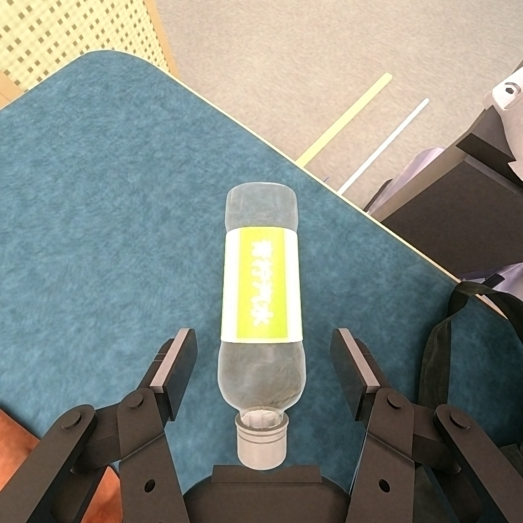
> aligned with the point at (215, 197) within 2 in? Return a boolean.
False
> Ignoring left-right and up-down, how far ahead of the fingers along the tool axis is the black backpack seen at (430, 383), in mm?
About 15 mm
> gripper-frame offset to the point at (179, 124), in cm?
8.7 cm to the left, 13.8 cm up, 15.5 cm forward
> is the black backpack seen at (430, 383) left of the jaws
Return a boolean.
False
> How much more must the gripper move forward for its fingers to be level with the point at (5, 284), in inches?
About 2.3 in
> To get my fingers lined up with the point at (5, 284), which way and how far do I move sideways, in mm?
217 mm to the left
